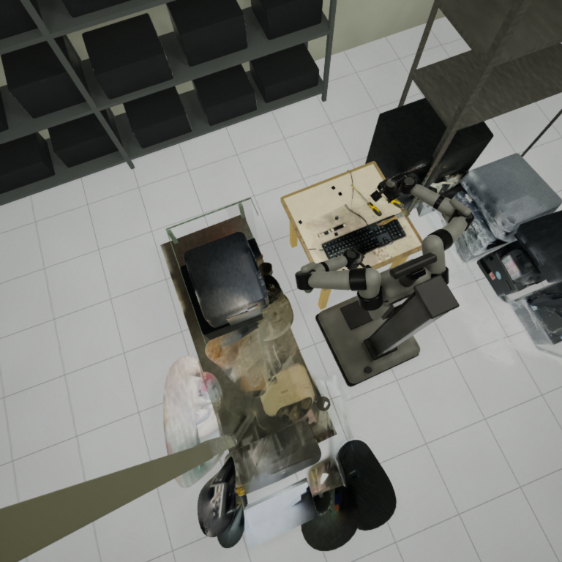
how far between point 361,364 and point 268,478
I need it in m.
approximately 0.80 meters
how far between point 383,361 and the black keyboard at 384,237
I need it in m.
approximately 0.74 meters
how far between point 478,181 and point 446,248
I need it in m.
approximately 1.00 meters
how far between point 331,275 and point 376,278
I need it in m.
approximately 0.17 meters
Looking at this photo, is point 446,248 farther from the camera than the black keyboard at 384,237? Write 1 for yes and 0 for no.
0
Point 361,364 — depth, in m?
approximately 2.31 meters
